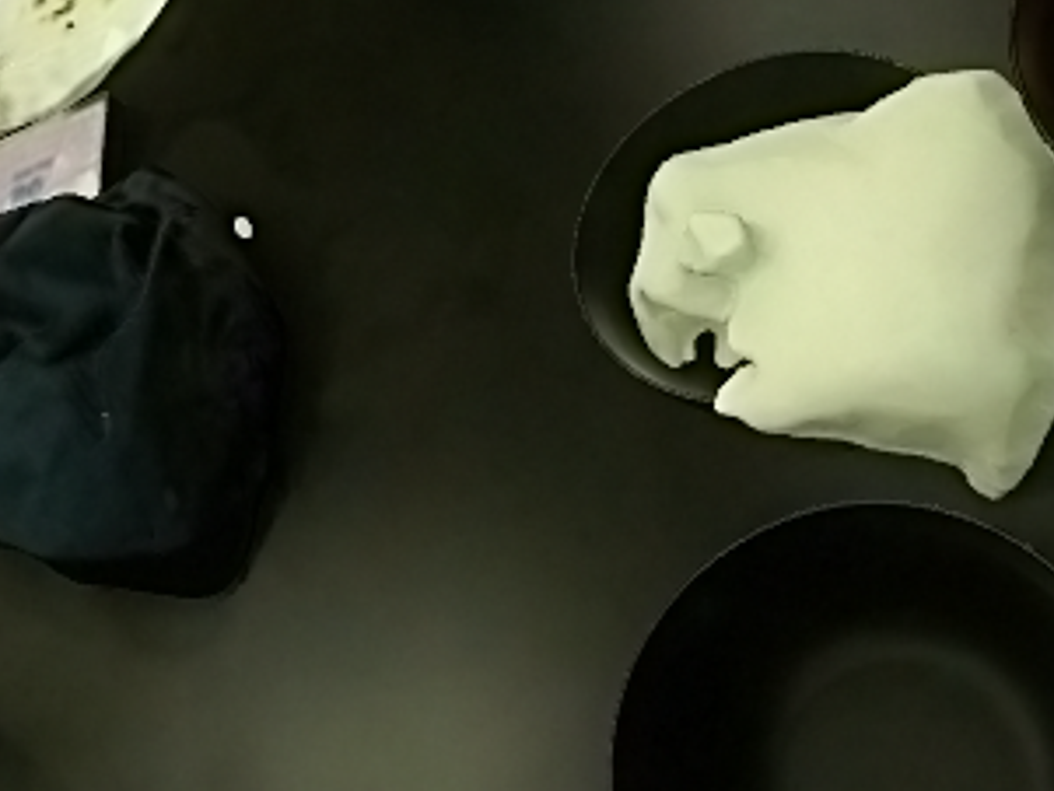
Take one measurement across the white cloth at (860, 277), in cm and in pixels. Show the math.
True size ~ 14.1 cm
Edges: (813, 437), (920, 77)
Size in pixels = sqrt((920 - 813)**2 + (437 - 77)**2) = 376 px
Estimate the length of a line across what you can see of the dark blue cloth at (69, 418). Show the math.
True size ~ 18.9 cm
Edges: (49, 566), (102, 192)
Size in pixels = sqrt((102 - 49)**2 + (566 - 192)**2) = 378 px
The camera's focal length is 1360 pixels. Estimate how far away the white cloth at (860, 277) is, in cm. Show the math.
Distance from the camera = focal length * true size / size in pixels = 1360 * 14.1 / 376 = 51.0 cm
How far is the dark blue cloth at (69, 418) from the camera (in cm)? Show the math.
Distance from the camera = focal length * true size / size in pixels = 1360 * 18.9 / 378 = 68.0 cm
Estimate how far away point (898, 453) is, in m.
0.544
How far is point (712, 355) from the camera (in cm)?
59.5
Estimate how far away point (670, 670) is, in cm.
49.0
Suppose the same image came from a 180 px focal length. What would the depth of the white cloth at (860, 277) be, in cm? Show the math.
Distance from the camera = focal length * true size / size in pixels = 180 * 14.1 / 376 = 6.8 cm
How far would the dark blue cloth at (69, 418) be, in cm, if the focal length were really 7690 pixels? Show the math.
Distance from the camera = focal length * true size / size in pixels = 7690 * 18.9 / 378 = 384.5 cm
